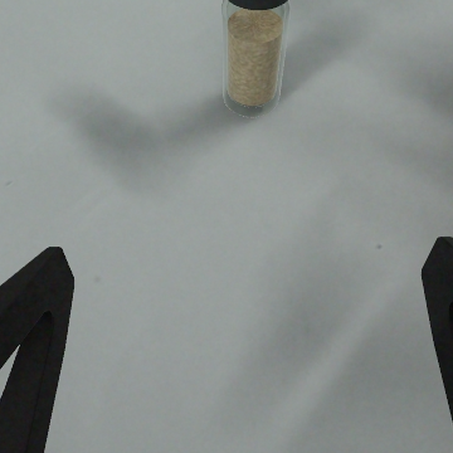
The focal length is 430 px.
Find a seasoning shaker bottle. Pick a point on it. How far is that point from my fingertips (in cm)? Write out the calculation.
Where the fingertips would meet: pixel (247, 258), depth: about 10.7 cm
Seasoning shaker bottle: pixel (246, 43), depth: about 23.6 cm
Forward = object depth - fingertip depth = 23.6 - 10.7 = 12.9 cm
Right of the fingertips: about 0.4 cm
Down from the fingertips: about -10.8 cm
Distance = sqrt(forward^2 + right^2 + down^2) = sqrt(12.9^2 + 0.4^2 + (-10.8)^2) = 16.8 cm
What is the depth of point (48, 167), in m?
0.27
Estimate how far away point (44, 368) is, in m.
0.10
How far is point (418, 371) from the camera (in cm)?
20.8
